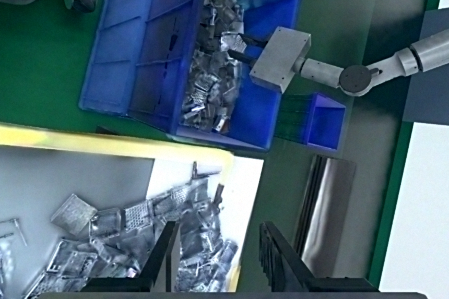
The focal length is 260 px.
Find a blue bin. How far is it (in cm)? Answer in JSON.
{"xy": [303, 116], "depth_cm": 172.4}
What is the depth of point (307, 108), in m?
1.71
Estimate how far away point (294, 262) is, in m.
0.13
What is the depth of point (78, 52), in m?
1.03
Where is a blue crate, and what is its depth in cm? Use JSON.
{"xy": [134, 0], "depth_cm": 85.5}
